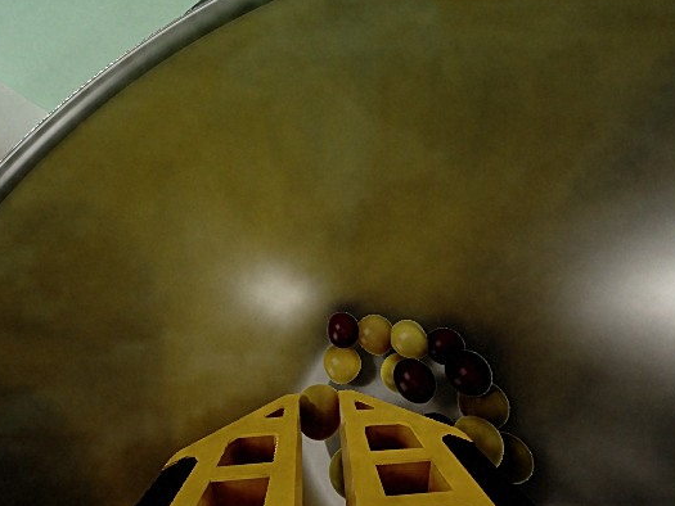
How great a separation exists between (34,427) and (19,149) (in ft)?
0.245

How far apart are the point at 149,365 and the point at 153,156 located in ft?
0.235

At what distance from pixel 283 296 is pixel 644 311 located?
0.363 feet

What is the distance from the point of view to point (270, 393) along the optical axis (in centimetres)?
11.1

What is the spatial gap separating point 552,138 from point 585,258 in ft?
0.118

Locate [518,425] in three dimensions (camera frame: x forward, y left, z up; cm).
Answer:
(9.5, -6.0, -5.9)

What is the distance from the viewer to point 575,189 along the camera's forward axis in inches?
3.00

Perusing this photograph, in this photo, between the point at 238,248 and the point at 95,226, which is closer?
the point at 95,226

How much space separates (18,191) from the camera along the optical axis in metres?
0.060

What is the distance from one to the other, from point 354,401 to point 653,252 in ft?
0.278

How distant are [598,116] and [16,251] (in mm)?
146

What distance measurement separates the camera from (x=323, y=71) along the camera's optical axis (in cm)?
7.3

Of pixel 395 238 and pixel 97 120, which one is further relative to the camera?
pixel 395 238

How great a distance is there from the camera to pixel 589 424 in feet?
0.277

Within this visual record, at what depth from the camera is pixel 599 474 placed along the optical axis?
8.1cm

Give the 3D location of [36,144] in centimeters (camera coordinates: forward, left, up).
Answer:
(5.8, 7.1, 2.5)

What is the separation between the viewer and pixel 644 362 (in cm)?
7.7

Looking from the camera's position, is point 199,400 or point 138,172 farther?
point 199,400

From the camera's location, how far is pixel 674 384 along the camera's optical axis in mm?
73

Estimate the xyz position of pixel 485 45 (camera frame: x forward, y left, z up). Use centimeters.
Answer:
(6.4, -3.4, 4.8)

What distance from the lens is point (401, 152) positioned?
3.49 inches
